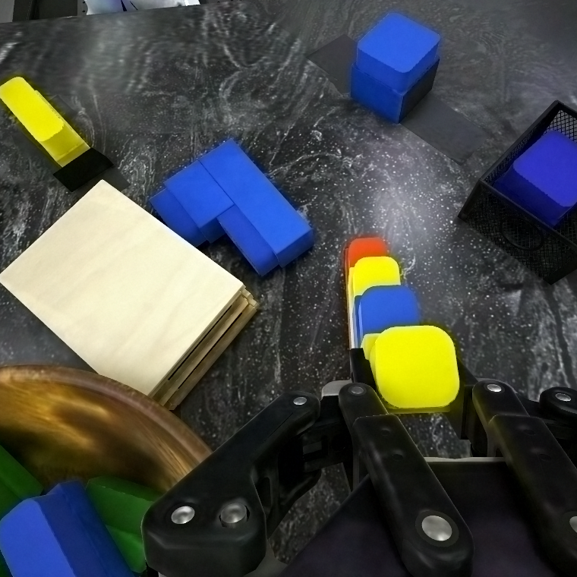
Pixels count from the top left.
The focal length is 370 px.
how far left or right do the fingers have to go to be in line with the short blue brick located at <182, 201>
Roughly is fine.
left by 6 in
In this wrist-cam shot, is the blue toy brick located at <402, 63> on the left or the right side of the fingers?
right
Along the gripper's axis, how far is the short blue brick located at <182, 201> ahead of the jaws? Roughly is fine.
7 in
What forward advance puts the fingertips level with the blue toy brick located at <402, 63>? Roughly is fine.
9 in
